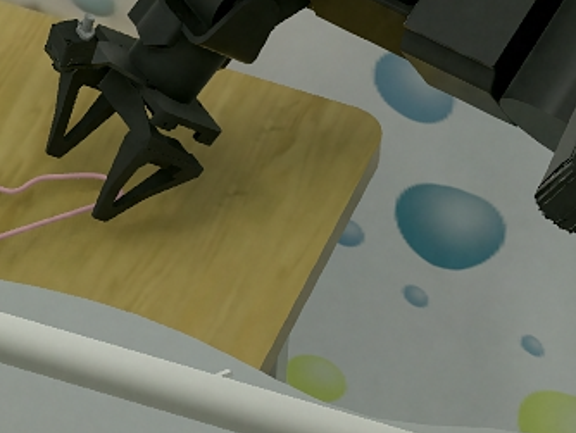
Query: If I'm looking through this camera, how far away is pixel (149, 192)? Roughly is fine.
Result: About 8 ft
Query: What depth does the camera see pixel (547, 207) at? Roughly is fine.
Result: About 6 ft
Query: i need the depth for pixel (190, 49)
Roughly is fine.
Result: About 8 ft
